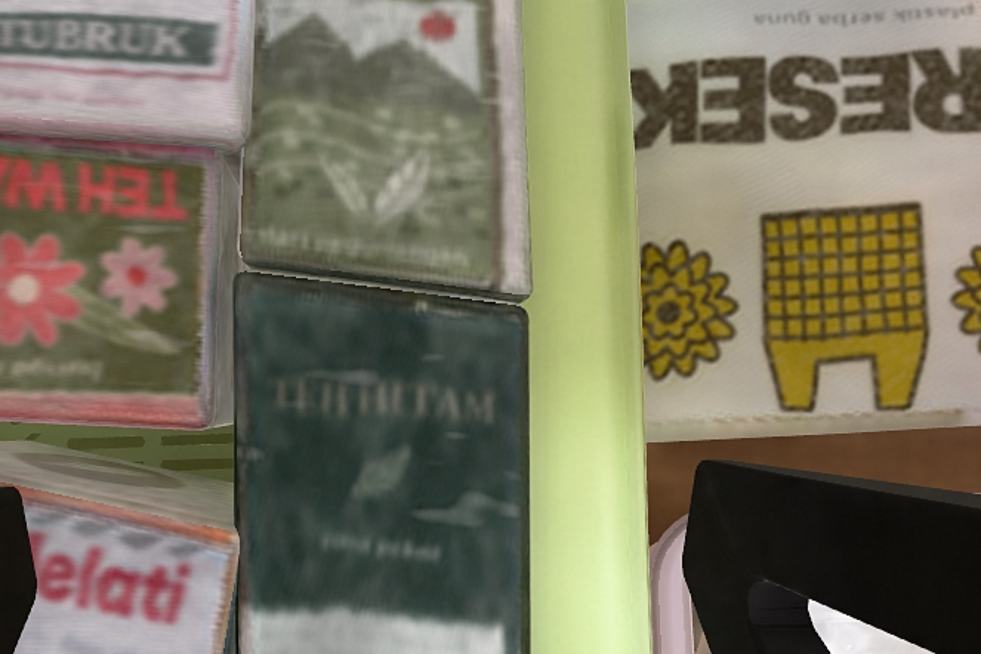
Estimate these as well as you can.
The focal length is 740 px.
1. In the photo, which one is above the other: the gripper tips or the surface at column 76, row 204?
The surface at column 76, row 204.
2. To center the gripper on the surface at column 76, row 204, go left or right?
Left.
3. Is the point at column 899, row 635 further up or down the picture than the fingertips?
Down.
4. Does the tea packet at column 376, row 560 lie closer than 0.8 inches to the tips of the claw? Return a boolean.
False
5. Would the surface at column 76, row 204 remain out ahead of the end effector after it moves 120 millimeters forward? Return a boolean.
False
